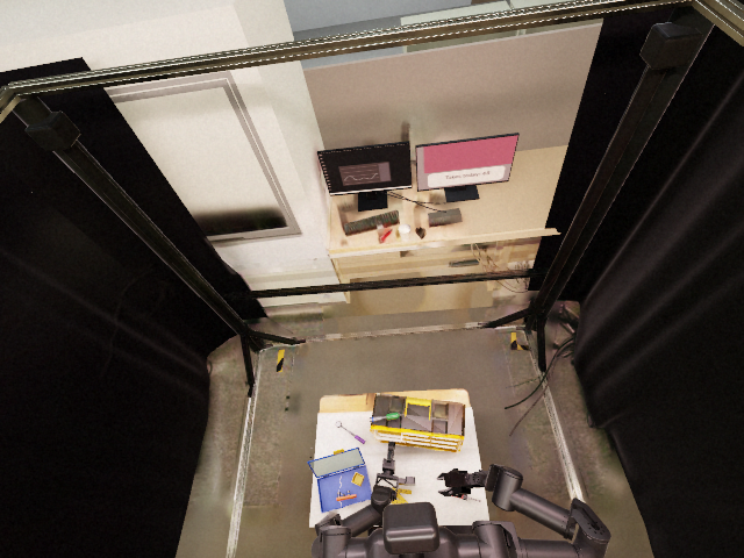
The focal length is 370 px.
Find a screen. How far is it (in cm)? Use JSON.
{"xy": [352, 171], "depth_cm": 234.6}
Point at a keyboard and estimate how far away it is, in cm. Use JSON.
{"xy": [349, 228], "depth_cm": 246.7}
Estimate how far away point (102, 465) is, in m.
1.766
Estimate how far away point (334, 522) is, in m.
1.359
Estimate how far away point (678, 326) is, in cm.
151.2
